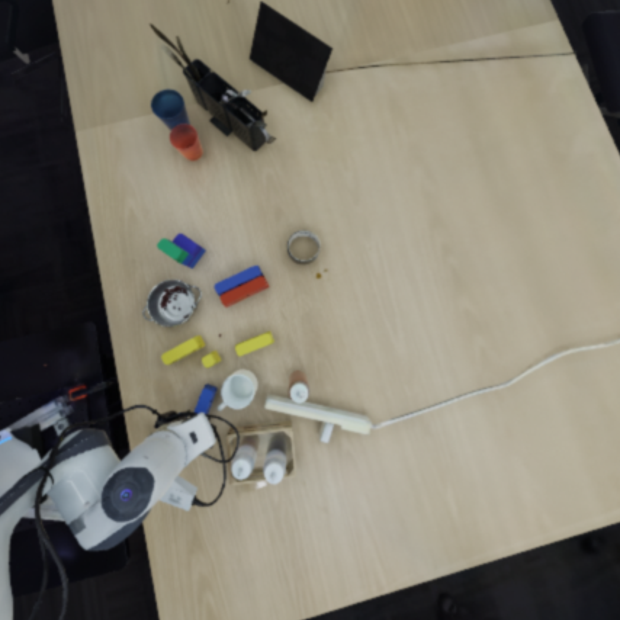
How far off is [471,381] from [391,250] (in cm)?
40.1

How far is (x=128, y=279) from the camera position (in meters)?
0.856

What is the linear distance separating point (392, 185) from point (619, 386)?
79.8 centimetres

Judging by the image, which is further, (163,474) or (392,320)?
(392,320)

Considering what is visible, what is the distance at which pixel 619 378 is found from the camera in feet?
3.045

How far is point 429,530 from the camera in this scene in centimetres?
89.6

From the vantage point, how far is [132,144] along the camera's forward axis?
85.8 cm

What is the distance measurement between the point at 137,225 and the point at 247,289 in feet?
1.235

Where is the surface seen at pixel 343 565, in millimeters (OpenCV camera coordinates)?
(72, 601, 884)

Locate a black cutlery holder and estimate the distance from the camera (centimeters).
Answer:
(217, 92), 83.0 centimeters

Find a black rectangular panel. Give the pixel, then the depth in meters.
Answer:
[273, 41], 0.805 meters

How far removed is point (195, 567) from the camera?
86.3 centimetres

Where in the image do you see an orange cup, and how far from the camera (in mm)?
(190, 141), 855 mm

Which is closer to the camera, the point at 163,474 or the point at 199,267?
the point at 163,474

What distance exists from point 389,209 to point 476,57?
572 mm

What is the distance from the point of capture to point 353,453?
888 mm

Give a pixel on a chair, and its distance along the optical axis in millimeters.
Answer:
(619, 68), 1197 millimeters

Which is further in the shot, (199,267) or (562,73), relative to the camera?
(562,73)

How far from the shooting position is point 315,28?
2.925ft

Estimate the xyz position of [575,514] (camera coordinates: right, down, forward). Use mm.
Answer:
(649, 489, 916)

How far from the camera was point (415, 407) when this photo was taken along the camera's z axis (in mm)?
898
